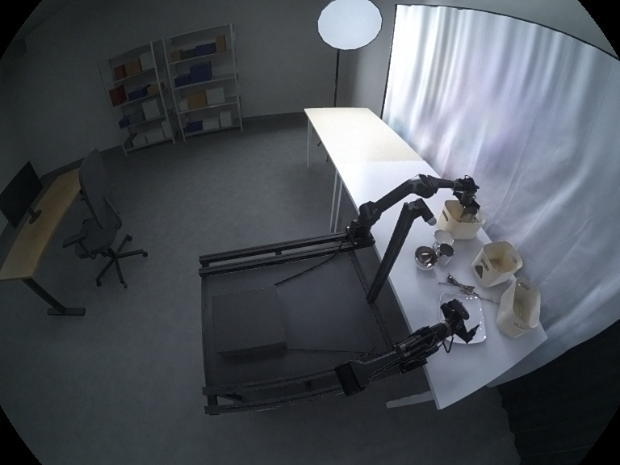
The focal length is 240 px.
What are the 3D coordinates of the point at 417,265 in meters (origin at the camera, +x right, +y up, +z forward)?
(0.484, -0.147, 1.019)

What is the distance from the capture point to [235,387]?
702mm

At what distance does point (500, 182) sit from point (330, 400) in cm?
165.1

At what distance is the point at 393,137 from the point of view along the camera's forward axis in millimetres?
1986

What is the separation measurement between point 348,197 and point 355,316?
5.887 feet

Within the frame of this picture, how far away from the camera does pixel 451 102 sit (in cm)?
132.7

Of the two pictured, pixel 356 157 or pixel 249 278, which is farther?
pixel 356 157

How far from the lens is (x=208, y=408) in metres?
0.636

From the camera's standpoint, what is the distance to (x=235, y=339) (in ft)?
2.552

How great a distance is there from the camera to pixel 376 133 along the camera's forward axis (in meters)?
2.020

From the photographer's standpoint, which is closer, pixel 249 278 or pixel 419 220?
pixel 249 278

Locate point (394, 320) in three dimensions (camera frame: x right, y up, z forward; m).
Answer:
(0.615, -0.644, 1.632)

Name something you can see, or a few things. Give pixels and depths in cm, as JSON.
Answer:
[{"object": "steel bowl", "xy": [421, 256], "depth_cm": 107.5}, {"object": "steel mug", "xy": [441, 250], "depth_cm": 109.0}]

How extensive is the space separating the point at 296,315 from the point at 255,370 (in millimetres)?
273

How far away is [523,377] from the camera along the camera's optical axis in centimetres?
94.5

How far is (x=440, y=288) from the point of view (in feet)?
3.193

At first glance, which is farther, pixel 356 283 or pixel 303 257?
pixel 303 257

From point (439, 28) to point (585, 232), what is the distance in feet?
5.151
